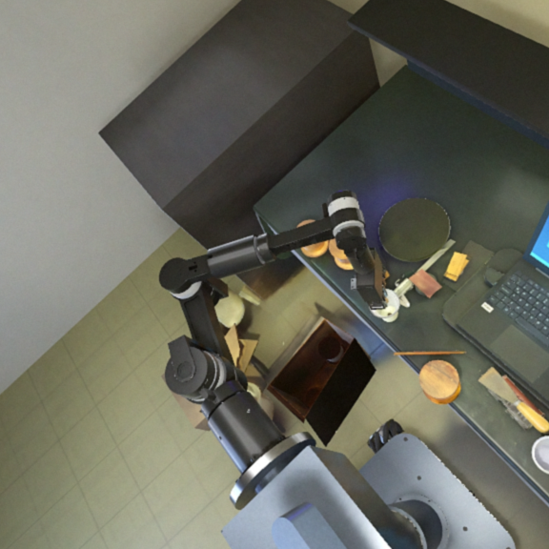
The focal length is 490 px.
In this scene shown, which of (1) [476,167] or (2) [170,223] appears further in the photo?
(2) [170,223]

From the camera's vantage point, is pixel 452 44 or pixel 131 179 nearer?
pixel 452 44

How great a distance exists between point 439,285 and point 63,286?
191.3 cm

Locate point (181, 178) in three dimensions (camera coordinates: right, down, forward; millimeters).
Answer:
(-300, -310, 1587)

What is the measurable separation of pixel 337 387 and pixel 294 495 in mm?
1066

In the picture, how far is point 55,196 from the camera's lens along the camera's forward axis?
212.6 cm

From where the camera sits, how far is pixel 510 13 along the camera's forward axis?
53.71 inches

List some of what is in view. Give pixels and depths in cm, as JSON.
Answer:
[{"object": "round dark turntable", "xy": [401, 239], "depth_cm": 137.7}, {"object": "scraper", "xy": [497, 387], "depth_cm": 114.4}, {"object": "dark laptop stand", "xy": [505, 255], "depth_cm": 125.8}]

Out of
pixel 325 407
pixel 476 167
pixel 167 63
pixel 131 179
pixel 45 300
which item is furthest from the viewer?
pixel 45 300

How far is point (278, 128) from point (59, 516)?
202.1 centimetres

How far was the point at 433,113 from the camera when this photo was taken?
1.518 meters

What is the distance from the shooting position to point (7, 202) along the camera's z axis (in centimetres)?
201.1

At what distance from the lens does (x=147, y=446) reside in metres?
2.274

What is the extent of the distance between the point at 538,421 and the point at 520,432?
0.055 metres

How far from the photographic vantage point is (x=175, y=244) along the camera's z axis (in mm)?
2668

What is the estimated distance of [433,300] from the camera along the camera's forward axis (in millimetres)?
1301

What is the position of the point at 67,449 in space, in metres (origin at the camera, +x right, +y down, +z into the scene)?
(-1.019, 0.860, 2.423)

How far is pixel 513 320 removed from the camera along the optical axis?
1.178m
